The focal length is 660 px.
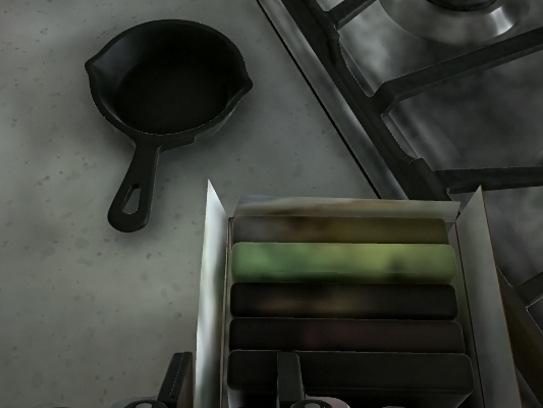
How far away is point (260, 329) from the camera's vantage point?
0.733 ft

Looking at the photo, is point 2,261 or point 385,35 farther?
point 385,35

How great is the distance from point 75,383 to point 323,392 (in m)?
0.16

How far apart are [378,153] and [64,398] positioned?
217mm

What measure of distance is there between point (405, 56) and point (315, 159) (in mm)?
134

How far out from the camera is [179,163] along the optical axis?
389 millimetres

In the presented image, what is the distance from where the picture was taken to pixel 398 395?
21.4 cm

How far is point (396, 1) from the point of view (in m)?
0.50

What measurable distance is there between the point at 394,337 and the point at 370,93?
22.2 centimetres

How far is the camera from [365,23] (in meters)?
0.49

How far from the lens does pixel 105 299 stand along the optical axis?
1.130 feet

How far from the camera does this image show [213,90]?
0.41 metres

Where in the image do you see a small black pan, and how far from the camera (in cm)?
[146,95], 41.0 cm

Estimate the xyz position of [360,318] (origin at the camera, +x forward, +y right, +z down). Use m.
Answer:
(0.230, 0.031, 0.040)

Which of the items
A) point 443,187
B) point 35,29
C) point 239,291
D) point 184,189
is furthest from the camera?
point 35,29

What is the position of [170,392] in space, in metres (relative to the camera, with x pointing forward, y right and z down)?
(0.177, -0.027, 0.051)

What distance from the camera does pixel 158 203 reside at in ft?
1.23

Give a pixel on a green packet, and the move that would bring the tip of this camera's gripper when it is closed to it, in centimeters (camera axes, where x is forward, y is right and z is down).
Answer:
[243, 261], offset (2.2, 0.2, -3.6)

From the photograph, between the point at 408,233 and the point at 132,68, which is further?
the point at 132,68
